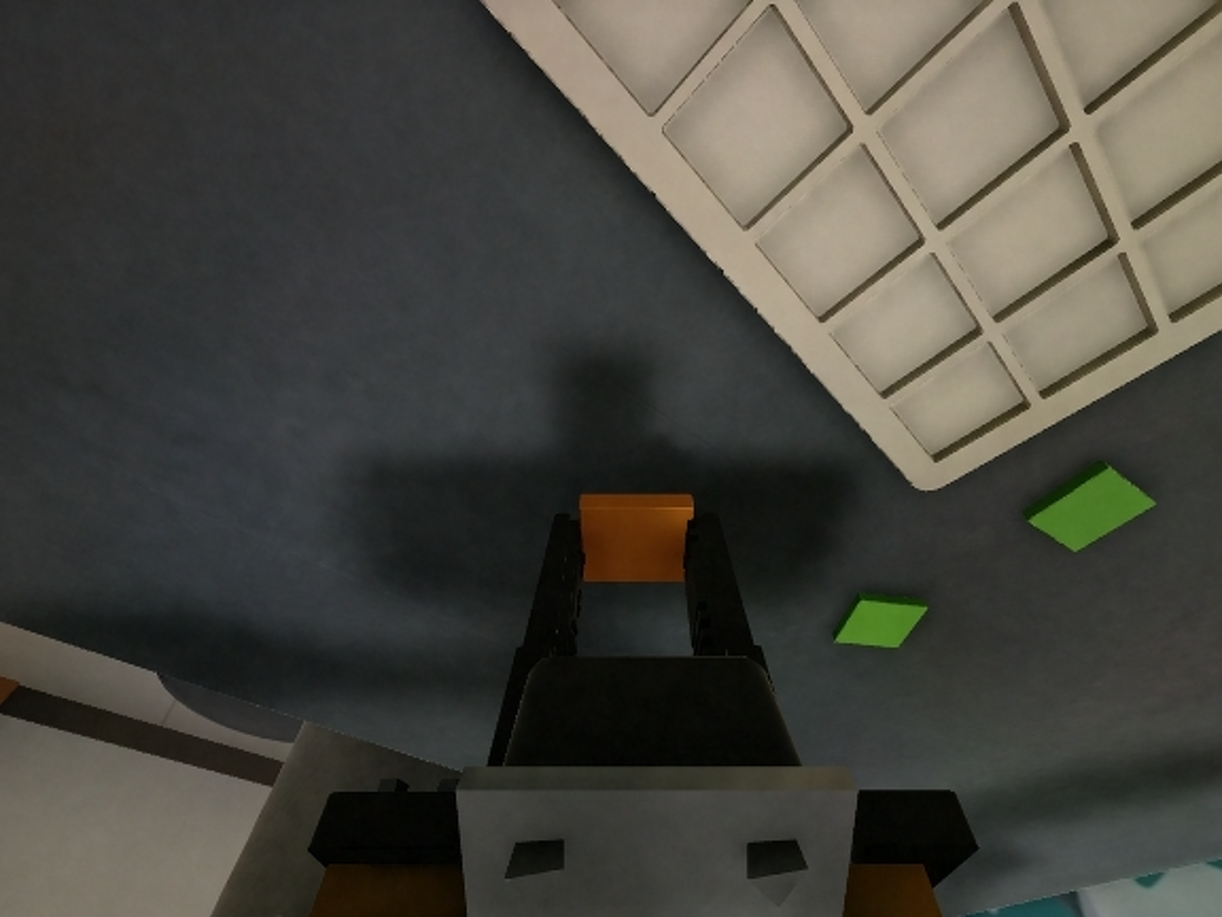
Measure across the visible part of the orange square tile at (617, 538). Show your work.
True size ~ 2.5 cm
Edge pixels: (581, 538), (685, 538)
Apparent size = 685 - 581 = 104 px
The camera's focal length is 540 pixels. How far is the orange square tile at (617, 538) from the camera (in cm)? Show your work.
Depth = focal length * true size / apparent size = 540 * 2.5 / 104 = 13.0 cm
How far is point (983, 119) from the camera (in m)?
0.108
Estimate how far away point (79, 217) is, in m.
0.125
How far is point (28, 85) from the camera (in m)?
0.109
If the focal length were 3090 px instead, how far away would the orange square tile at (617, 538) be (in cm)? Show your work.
Depth = focal length * true size / apparent size = 3090 * 2.5 / 104 = 74.3 cm
